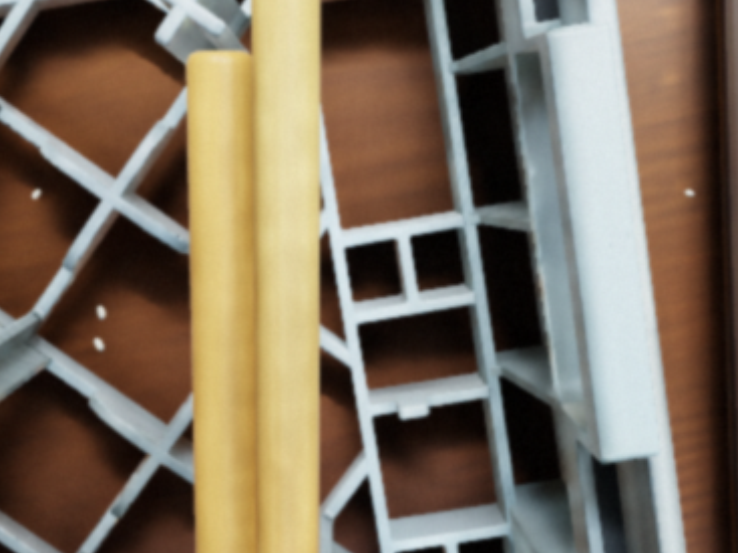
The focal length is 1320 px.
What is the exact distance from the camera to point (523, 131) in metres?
0.227

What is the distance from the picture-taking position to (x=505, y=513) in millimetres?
281

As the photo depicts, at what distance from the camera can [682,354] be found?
0.299m

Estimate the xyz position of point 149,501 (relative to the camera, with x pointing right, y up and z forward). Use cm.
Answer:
(-5.0, -5.2, 29.7)

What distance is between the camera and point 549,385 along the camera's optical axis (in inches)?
9.79

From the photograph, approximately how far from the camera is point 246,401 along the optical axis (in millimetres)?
157

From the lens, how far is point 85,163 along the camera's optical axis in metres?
0.271

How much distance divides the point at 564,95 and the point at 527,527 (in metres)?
0.106

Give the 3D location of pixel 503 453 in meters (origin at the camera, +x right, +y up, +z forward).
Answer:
(0.028, -0.038, 0.280)

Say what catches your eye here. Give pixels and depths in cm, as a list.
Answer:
- wooden chopstick [284, 242]: 15.3 cm

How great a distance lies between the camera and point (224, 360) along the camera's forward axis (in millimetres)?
155

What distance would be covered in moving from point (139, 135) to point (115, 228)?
2.1 cm

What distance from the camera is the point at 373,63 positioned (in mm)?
290
